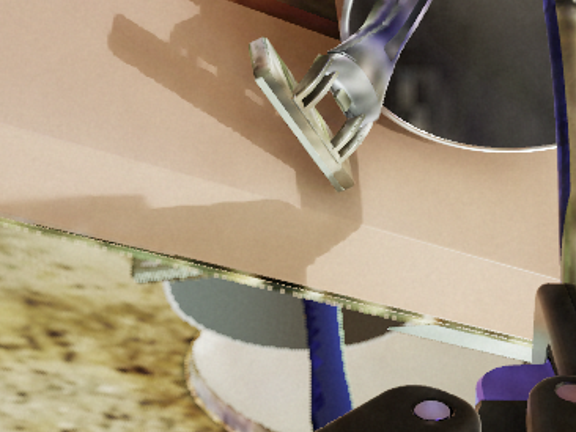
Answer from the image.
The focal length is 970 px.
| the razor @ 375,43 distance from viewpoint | 19 cm. |
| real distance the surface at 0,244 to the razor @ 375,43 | 8 cm. |
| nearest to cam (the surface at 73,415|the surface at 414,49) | The surface at 73,415. |
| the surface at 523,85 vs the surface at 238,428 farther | The surface at 523,85. |
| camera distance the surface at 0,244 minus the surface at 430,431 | 8 cm. |
